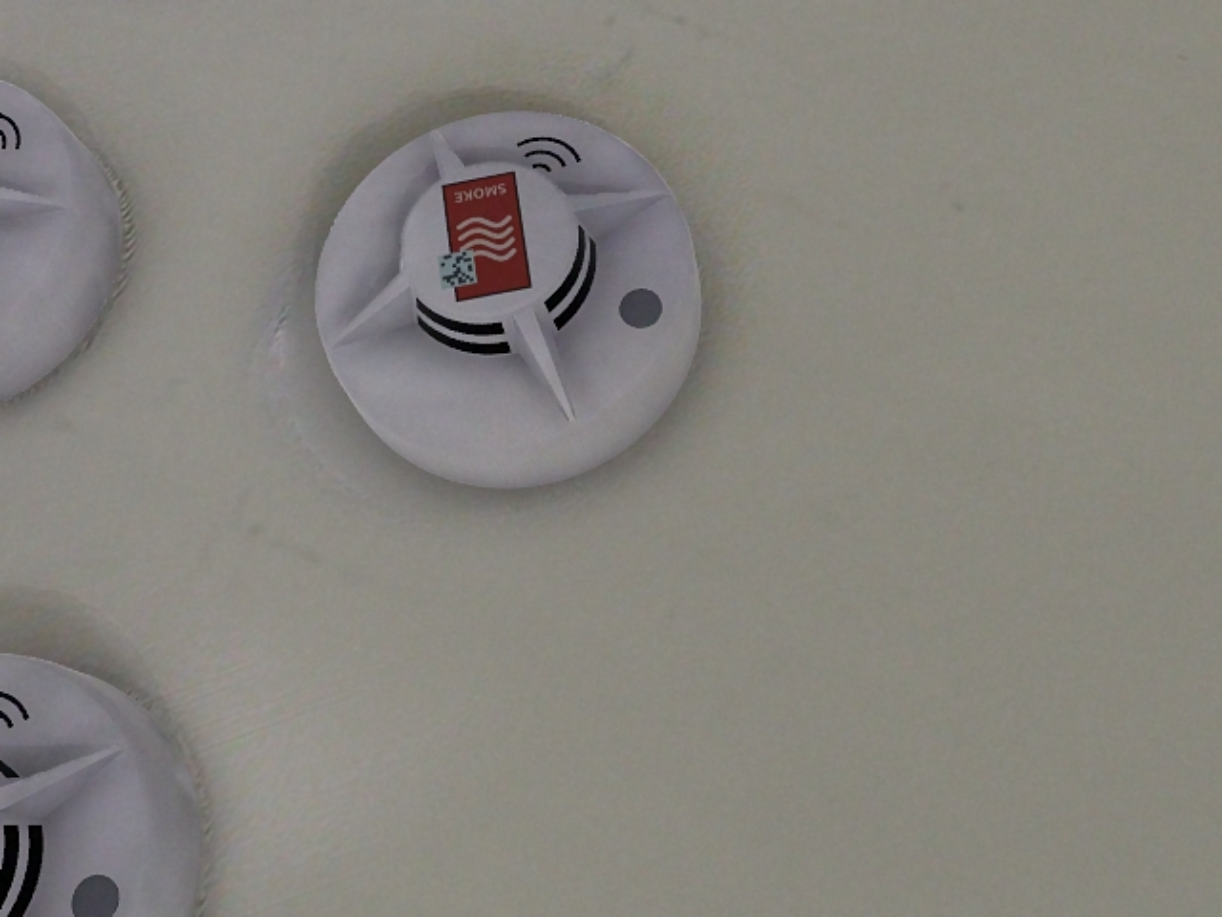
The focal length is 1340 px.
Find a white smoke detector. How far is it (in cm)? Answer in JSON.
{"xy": [487, 327], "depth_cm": 31.1}
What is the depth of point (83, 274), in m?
0.357
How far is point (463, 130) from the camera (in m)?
0.345
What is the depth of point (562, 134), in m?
0.341
